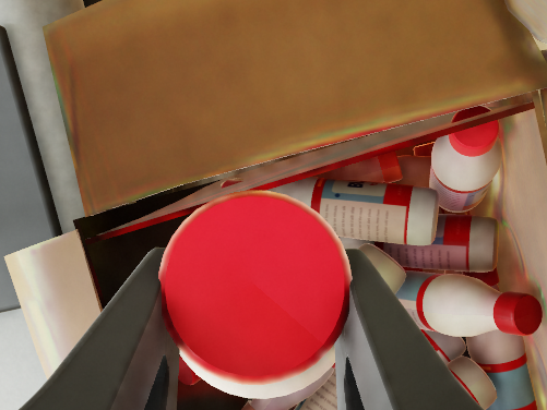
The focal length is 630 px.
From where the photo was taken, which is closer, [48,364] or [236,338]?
[236,338]

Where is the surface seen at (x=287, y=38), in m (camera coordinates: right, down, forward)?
(0.007, -0.078, 0.301)

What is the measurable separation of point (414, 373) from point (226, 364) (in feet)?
0.081

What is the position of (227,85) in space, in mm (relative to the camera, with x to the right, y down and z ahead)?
(-22, -58, 309)

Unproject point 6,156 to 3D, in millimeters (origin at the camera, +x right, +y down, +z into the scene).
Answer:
(-191, -35, 450)

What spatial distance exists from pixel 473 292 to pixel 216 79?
205 millimetres

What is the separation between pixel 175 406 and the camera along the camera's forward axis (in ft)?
0.296

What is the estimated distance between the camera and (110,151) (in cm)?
32.5

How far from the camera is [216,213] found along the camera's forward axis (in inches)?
3.13

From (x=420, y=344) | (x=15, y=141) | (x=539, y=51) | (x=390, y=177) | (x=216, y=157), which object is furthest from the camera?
(x=390, y=177)

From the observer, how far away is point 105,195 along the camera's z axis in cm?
32.8

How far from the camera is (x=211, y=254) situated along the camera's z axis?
0.079 meters

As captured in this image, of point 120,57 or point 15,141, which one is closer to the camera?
point 120,57

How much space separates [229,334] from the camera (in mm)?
77

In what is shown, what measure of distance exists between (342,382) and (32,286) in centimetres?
33.5

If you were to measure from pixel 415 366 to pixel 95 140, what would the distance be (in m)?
0.289

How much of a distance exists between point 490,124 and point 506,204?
9.7 centimetres

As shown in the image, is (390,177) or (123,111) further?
(390,177)

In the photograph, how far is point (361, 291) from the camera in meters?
0.077

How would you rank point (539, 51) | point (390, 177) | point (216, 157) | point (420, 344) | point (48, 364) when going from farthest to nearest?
point (390, 177)
point (48, 364)
point (216, 157)
point (539, 51)
point (420, 344)

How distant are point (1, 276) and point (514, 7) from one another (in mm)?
381

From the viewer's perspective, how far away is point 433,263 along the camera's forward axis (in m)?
0.446

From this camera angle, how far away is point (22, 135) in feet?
1.465
